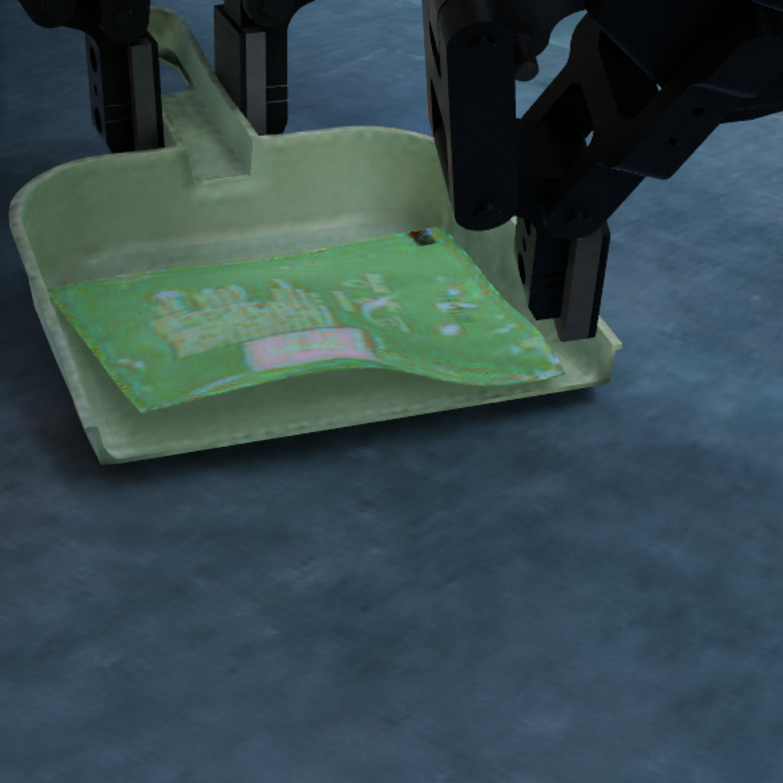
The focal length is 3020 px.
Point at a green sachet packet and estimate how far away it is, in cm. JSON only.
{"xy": [156, 318], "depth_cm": 69.7}
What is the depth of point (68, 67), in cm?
89.8
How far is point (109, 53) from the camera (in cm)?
73.9
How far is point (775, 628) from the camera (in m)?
0.599
